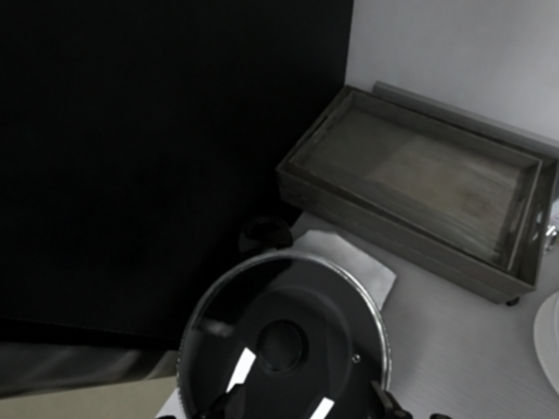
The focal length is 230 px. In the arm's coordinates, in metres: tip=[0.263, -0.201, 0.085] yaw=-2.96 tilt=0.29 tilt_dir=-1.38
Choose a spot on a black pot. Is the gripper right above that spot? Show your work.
Black pot: pixel (249, 243)
Going straight down, the gripper lands at: (309, 377)
Error right in the picture ≈ -0.091 m
Error up in the picture ≈ 0.170 m
Picture right, in the arm's axes = (cos(yaw), sin(yaw)) = (cos(-2.96), sin(-2.96)) = (-0.984, -0.181)
Picture up, in the arm's axes = (-sin(yaw), cos(yaw)) = (0.181, -0.984)
Move = error right × picture right + error up × picture up = -0.091 × (-0.984, -0.181) + 0.170 × (0.181, -0.984) = (0.120, -0.151) m
New position = tip + move = (0.263, -0.201) + (0.120, -0.151) = (0.383, -0.352) m
Distance to move = √(0.120² + (-0.151)²) = 0.193 m
Lined up (within 0.02 m)? 0.193 ≥ 0.02, so no
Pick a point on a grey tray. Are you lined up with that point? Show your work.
Grey tray: pixel (527, 268)
Going straight down, the gripper lands at: (309, 377)
Error right in the picture ≈ 0.342 m
Error up in the picture ≈ 0.146 m
Picture right, in the arm's axes = (cos(yaw), sin(yaw)) = (cos(-2.96), sin(-2.96)) = (-0.984, -0.181)
Picture up, in the arm's axes = (-sin(yaw), cos(yaw)) = (0.181, -0.984)
Move = error right × picture right + error up × picture up = 0.342 × (-0.984, -0.181) + 0.146 × (0.181, -0.984) = (-0.310, -0.206) m
New position = tip + move = (0.263, -0.201) + (-0.310, -0.206) = (-0.047, -0.407) m
Distance to move = √((-0.310)² + (-0.206)²) = 0.372 m
Lined up (within 0.02 m)? 0.372 ≥ 0.02, so no
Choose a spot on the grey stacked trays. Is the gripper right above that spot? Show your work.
Grey stacked trays: pixel (337, 222)
Going straight down, the gripper lands at: (309, 377)
Error right in the picture ≈ 0.051 m
Error up in the picture ≈ 0.261 m
Picture right, in the arm's axes = (cos(yaw), sin(yaw)) = (cos(-2.96), sin(-2.96)) = (-0.984, -0.181)
Picture up, in the arm's axes = (-sin(yaw), cos(yaw)) = (0.181, -0.984)
Move = error right × picture right + error up × picture up = 0.051 × (-0.984, -0.181) + 0.261 × (0.181, -0.984) = (-0.003, -0.266) m
New position = tip + move = (0.263, -0.201) + (-0.003, -0.266) = (0.260, -0.467) m
Distance to move = √((-0.003)² + (-0.266)²) = 0.266 m
Lined up (within 0.02 m)? 0.266 ≥ 0.02, so no
